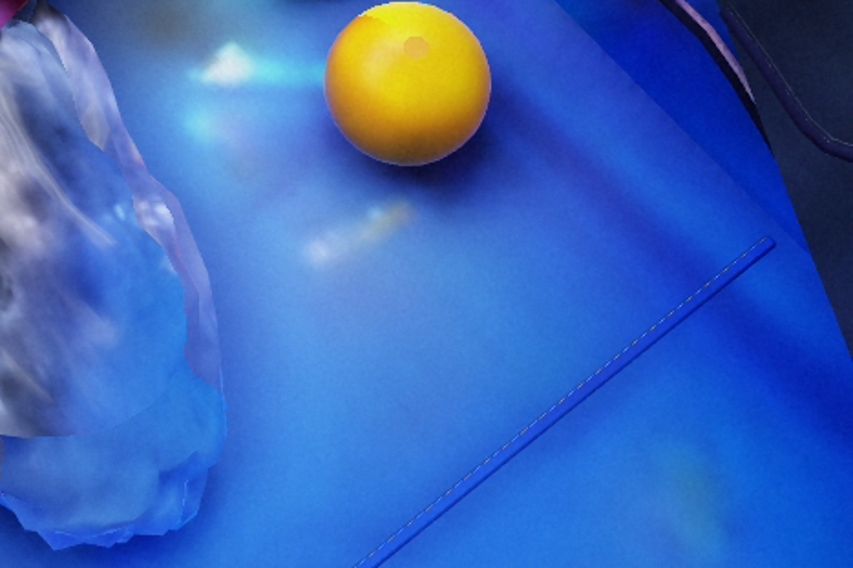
(1) I'm about to grab the orange at column 408, row 72. How wide is it in millimeters?
Solution: about 49 mm
(2) Tell me the distance from the camera to the orange at column 408, row 72. Answer in millimeters.
Solution: about 876 mm
